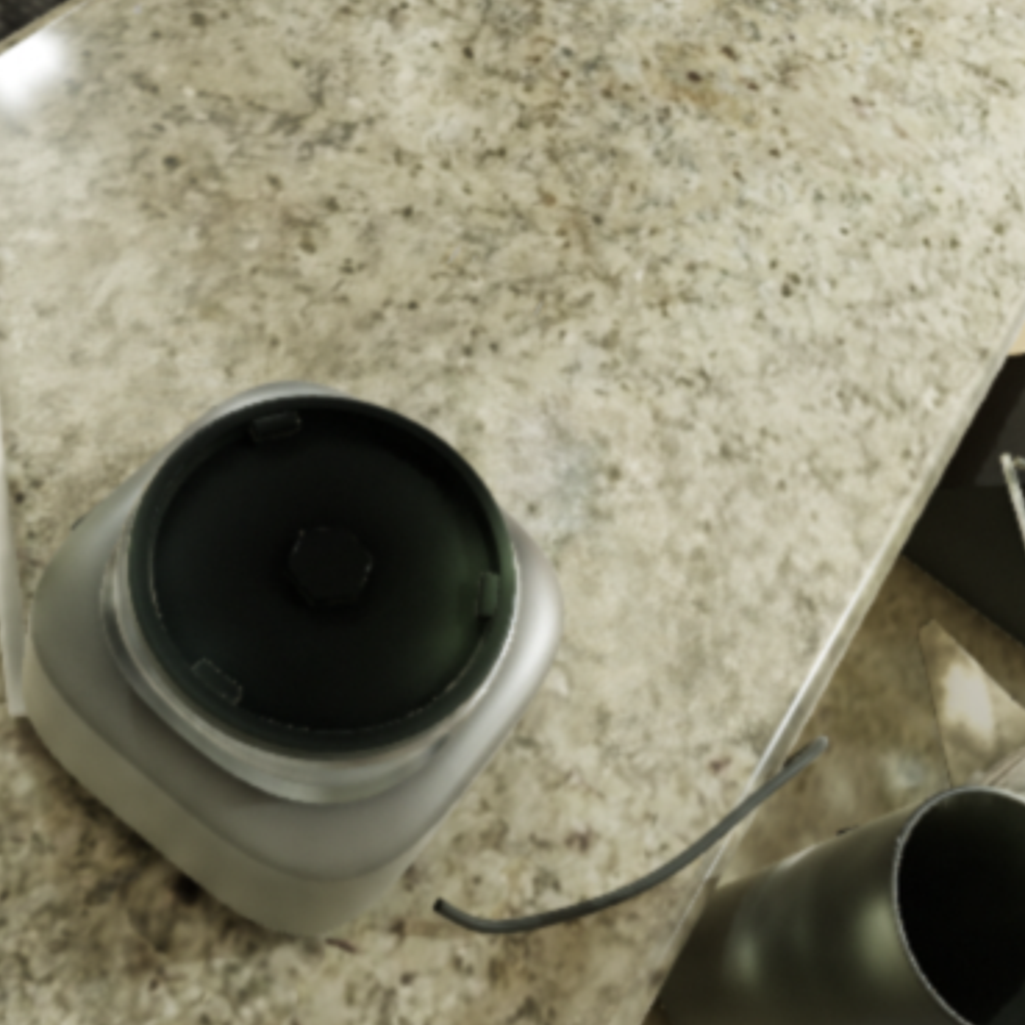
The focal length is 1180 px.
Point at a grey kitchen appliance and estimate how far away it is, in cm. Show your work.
Position in the image: (331, 579)
Edges: (130, 826), (451, 447)
Apparent size = sqrt((451 - 130)**2 + (826 - 447)**2) = 497 px
Physical size ~ 16.9 cm
Distance from the camera = focal length * physical size / apparent size = 1180 * 16.9 / 497 = 40.1 cm
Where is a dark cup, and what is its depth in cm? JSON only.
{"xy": [873, 923], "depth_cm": 39.1}
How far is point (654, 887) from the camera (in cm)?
47.4
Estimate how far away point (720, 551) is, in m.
0.553
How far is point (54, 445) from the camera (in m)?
0.489
